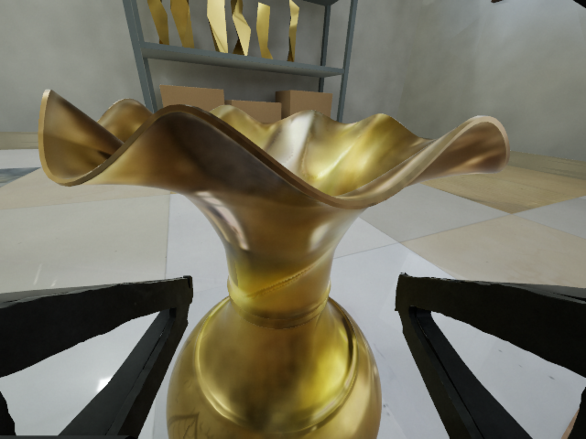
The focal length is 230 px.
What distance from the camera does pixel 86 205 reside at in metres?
0.776

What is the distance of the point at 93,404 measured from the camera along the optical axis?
2.29 inches

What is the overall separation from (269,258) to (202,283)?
452 mm

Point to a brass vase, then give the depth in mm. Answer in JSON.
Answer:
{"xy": [222, 380], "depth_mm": 96}

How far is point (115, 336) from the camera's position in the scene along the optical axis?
35.4 centimetres

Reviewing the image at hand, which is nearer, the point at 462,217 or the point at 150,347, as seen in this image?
the point at 150,347

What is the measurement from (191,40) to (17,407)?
185.3 cm

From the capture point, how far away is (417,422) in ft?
0.896

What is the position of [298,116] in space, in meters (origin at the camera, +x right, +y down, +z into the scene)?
(0.003, -0.055, 0.120)

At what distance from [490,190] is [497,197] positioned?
0.347 ft

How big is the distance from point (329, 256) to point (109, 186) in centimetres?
118.7

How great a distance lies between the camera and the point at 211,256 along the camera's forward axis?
1.802ft

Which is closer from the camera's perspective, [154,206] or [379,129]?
[379,129]

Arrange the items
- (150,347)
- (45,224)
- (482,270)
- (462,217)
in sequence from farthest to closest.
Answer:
(462,217) → (45,224) → (482,270) → (150,347)

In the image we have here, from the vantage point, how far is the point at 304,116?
0.119 metres

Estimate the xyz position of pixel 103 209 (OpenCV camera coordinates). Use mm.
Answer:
(-630, -32, 751)

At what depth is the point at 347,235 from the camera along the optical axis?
0.672 m

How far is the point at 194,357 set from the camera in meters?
0.109
